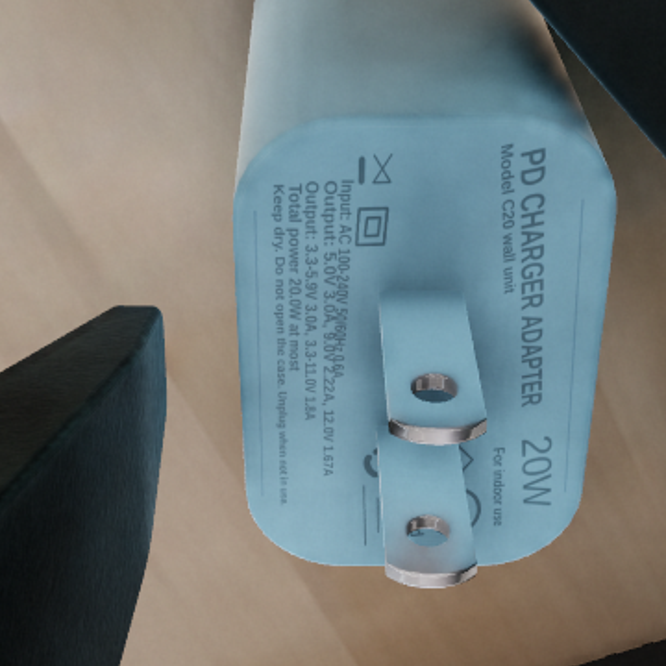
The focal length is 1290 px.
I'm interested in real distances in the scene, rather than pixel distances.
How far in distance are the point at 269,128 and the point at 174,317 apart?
61mm

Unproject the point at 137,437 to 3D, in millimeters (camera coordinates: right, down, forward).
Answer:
(-15, 8, 97)

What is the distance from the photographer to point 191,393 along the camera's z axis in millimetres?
157

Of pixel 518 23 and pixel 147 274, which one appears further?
pixel 147 274

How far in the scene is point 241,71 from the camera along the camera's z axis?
0.134 meters

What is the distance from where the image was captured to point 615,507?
16.8cm

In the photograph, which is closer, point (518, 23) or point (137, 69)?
point (518, 23)

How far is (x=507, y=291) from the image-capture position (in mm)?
97

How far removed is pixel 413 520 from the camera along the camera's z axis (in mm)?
95

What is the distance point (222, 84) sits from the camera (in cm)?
13.4

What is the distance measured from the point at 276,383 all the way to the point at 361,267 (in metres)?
0.012

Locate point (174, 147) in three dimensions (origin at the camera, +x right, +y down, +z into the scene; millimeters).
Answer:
(-17, -20, 138)

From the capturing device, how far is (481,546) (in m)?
0.112

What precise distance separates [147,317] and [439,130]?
0.030 meters

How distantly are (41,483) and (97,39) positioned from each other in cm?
6.8

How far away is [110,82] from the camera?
0.439 feet

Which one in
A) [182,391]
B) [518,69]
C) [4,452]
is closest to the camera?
[4,452]
